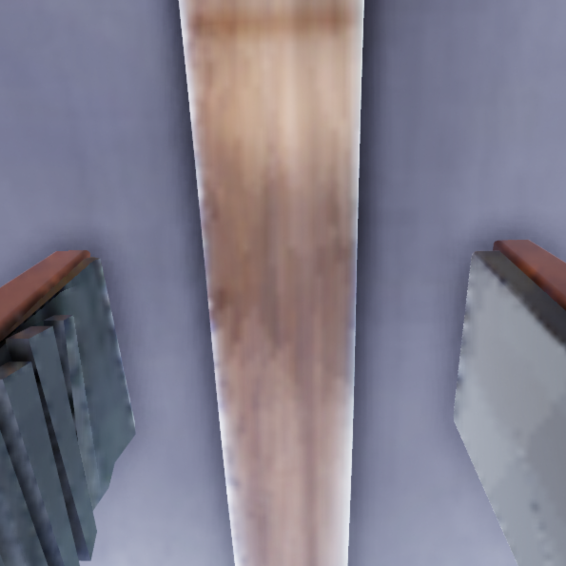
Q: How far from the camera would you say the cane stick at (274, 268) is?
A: 0.057 metres.
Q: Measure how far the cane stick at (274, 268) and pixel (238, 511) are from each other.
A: 0.041 metres or so.
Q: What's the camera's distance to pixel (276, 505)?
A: Close to 0.072 metres.
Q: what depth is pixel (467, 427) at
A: Around 0.065 metres.
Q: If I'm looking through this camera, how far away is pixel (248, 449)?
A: Its depth is about 0.069 metres.
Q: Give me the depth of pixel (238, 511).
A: About 0.077 metres.
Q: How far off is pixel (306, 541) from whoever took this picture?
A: Roughly 0.075 metres.
